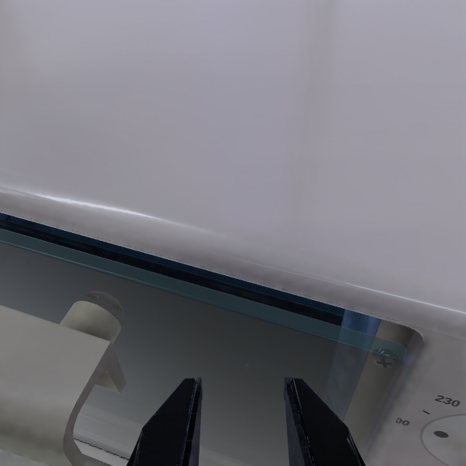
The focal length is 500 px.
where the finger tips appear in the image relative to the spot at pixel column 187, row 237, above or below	below
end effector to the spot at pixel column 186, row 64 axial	0.08 meters
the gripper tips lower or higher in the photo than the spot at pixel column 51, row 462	higher
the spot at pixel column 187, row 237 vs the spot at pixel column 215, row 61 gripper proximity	the spot at pixel column 187, row 237
